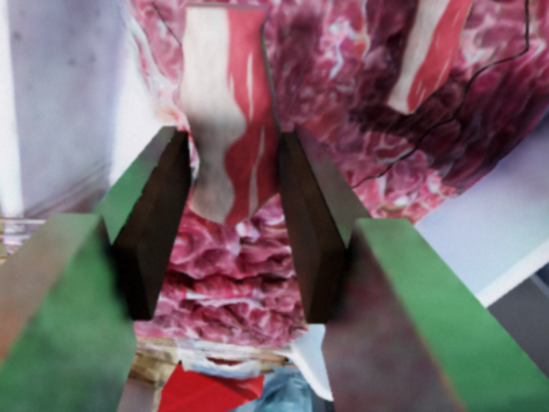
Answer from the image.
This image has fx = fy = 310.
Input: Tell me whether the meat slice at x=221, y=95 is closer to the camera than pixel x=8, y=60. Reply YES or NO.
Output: YES
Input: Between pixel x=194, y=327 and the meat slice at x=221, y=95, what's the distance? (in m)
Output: ~0.169 m
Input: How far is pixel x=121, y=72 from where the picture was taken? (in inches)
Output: ~6.2 in
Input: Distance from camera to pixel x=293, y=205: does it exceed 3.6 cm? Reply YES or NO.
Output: YES
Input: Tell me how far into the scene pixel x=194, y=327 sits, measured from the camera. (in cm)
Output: ~19.2 cm
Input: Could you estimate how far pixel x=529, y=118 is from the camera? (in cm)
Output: ~17.0 cm
